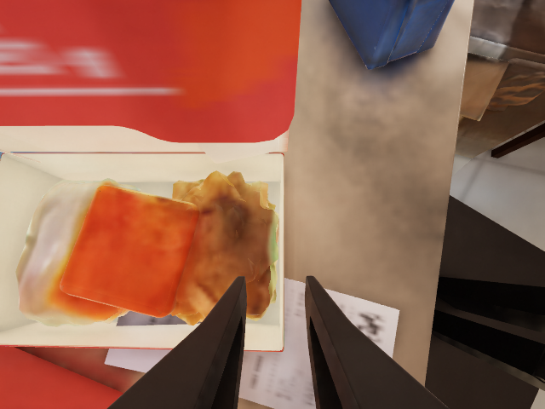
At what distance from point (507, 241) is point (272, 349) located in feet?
3.04

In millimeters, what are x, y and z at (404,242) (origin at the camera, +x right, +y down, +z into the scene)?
(93, 27, 188)

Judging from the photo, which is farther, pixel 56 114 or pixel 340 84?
pixel 340 84

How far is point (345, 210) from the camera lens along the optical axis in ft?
0.64

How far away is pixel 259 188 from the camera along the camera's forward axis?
16.6 centimetres

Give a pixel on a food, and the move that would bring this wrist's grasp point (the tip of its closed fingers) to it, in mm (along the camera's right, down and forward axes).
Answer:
[133,240], offset (-78, -14, 39)

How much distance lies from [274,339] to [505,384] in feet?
2.96

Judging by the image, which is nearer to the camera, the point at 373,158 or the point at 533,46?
the point at 373,158

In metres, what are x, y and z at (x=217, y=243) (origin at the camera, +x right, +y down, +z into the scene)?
(-0.031, 0.022, 0.151)

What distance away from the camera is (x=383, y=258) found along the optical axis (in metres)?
0.19

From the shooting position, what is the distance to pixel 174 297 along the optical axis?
145 millimetres

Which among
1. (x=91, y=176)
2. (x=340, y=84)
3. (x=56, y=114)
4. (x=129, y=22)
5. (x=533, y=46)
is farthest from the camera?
(x=533, y=46)

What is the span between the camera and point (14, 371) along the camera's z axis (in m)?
0.16

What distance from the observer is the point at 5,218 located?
0.16 metres

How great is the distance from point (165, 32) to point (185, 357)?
69 mm

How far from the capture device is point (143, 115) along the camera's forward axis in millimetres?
77

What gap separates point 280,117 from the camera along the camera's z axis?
0.08m

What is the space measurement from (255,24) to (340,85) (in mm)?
180
